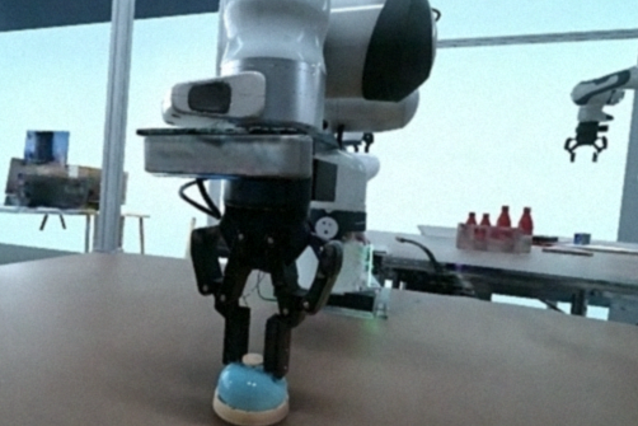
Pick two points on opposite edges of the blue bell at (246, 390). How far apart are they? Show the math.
Real size ≈ 6.2 cm
Endpoints: (214, 390), (287, 390)
Size in pixels = 287 - 214 = 73 px
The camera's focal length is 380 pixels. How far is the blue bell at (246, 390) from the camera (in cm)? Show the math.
Depth = focal length · real size / size in pixels = 380 · 6.2 / 73 = 32.3 cm
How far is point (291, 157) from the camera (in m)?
0.221
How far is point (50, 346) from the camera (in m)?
0.428
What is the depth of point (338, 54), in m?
0.348
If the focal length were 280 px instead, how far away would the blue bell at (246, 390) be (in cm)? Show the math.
Depth = focal length · real size / size in pixels = 280 · 6.2 / 73 = 23.8 cm
